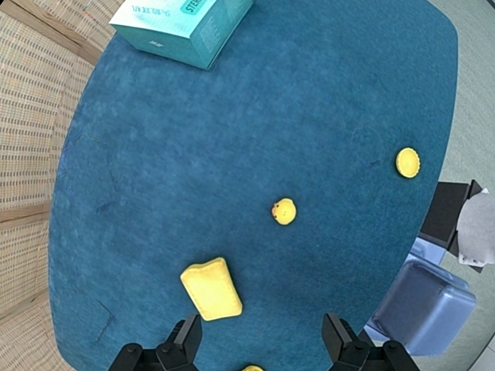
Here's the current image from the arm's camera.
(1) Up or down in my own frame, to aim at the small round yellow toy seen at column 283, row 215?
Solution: up
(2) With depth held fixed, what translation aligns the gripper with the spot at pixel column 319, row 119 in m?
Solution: right: 0.091 m, up: 0.203 m
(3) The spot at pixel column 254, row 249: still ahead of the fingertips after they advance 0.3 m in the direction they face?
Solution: no
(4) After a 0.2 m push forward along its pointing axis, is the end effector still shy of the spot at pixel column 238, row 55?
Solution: no
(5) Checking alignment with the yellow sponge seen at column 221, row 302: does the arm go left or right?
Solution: left
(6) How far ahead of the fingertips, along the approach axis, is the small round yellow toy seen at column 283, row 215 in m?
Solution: 0.161 m
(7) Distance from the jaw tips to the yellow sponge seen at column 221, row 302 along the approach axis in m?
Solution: 0.175 m
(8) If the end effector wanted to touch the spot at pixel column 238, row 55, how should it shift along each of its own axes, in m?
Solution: left: 0.035 m, up: 0.314 m, forward: 0.173 m
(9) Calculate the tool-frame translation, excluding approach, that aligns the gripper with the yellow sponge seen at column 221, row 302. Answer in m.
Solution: left: 0.061 m, down: 0.082 m
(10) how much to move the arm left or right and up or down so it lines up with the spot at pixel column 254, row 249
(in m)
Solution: left: 0.007 m, up: 0.003 m
